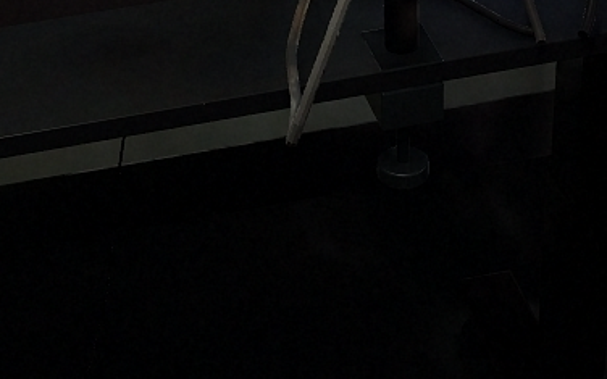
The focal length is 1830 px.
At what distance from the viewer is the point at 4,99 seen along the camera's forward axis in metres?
1.308

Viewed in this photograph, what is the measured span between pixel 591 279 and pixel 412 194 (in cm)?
73.9

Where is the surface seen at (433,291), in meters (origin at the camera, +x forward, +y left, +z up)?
(2.446, -0.173, -0.135)

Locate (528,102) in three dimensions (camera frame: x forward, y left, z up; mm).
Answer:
(2612, -322, 124)

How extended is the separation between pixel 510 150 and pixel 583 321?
75.0 centimetres

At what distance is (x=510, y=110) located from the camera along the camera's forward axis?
8.572 feet

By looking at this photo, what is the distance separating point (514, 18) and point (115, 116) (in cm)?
31.2

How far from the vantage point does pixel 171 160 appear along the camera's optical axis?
252.2 cm

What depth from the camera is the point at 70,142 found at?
1287mm

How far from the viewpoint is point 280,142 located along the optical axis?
254.9 centimetres

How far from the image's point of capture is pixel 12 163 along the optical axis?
2.468 meters

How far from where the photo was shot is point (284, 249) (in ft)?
8.300

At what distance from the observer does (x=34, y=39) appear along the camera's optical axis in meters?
1.370

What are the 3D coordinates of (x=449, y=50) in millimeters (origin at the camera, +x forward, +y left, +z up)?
(1338, -107, 102)

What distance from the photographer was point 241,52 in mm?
1346

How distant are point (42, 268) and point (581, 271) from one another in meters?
0.899
